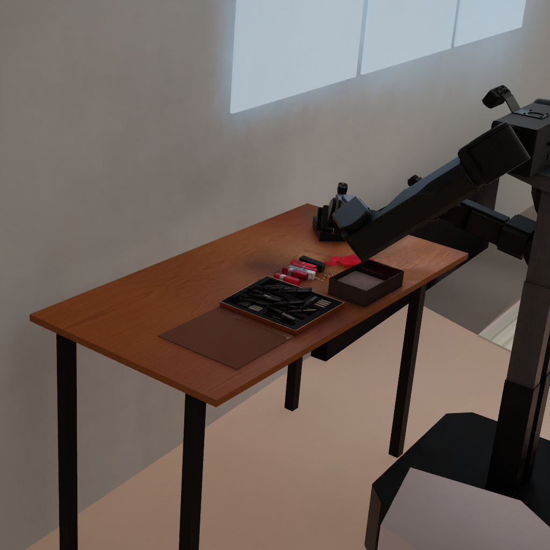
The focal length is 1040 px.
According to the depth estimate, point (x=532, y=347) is 2.66 m from the camera.
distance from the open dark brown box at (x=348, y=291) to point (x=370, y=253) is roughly 0.27 m
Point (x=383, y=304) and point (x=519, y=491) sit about 0.65 m from each other.
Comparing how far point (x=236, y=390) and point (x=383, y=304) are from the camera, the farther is point (x=383, y=304).
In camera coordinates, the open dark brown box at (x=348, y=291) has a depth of 2.76 m.
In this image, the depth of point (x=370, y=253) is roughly 2.51 m.
